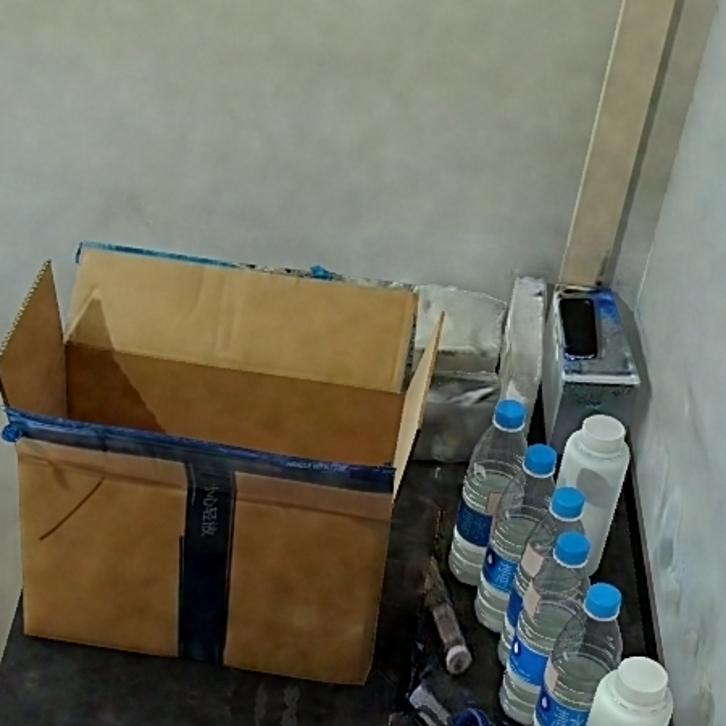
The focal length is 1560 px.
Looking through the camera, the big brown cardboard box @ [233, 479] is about 1.4 meters away.
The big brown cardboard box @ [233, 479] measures 0.3 meters across.
